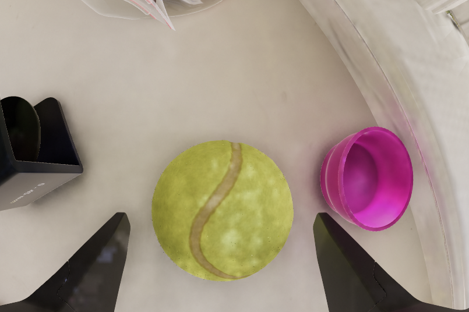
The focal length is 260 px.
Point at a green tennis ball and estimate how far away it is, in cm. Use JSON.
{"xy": [204, 233], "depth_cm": 8.4}
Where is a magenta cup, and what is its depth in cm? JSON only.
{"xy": [378, 165], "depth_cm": 14.9}
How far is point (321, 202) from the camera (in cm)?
15.5
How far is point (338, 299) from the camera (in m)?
0.085
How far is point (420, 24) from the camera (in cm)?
8.3
